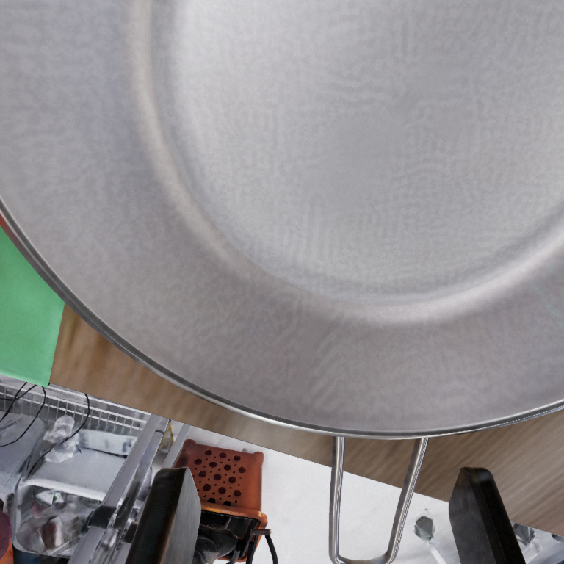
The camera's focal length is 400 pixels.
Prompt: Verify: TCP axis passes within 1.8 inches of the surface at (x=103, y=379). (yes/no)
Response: no

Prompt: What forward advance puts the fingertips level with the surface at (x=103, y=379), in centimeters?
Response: 2.0

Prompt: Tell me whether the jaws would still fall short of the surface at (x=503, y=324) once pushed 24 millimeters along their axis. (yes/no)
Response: no

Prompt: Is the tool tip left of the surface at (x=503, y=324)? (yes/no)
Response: yes

